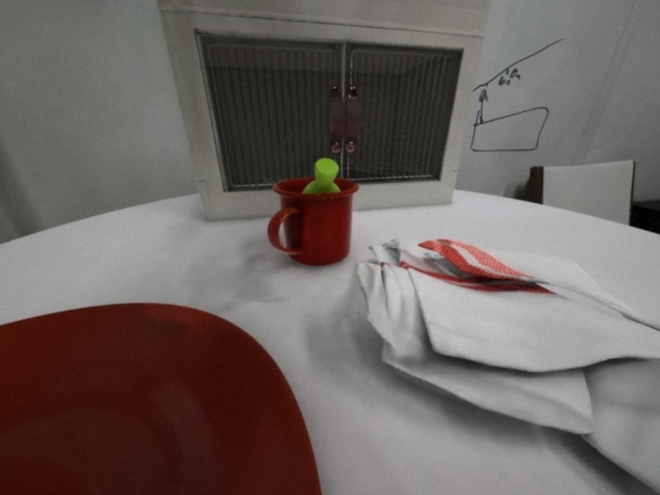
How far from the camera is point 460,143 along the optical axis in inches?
17.79

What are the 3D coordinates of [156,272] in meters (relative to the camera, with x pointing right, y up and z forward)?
(-0.186, -0.027, 0.266)

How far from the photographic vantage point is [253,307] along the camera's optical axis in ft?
0.695

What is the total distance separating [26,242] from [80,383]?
349 millimetres

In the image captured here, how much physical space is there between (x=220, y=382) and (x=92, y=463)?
2.35 inches

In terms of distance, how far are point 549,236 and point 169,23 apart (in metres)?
0.571

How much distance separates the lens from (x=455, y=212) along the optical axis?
1.477 ft

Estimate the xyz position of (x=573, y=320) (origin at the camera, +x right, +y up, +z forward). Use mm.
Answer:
(133, -40, 135)

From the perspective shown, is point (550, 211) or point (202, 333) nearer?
point (202, 333)

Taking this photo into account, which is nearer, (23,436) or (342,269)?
(23,436)

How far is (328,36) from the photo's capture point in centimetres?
34.3

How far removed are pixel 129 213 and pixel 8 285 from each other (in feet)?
0.773

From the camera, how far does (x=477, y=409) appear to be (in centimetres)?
13.4

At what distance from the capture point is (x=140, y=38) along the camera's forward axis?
21.15 inches

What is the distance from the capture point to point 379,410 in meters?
0.134

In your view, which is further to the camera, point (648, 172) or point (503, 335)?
point (648, 172)

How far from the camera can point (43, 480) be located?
0.352ft
